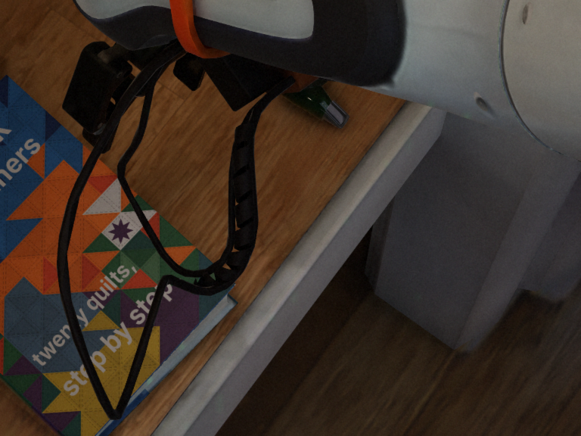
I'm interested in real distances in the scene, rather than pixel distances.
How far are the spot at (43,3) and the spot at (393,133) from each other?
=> 0.30 m
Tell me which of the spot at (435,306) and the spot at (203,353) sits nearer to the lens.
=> The spot at (203,353)
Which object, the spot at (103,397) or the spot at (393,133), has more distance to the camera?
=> The spot at (393,133)
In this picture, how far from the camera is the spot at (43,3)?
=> 1.24 m
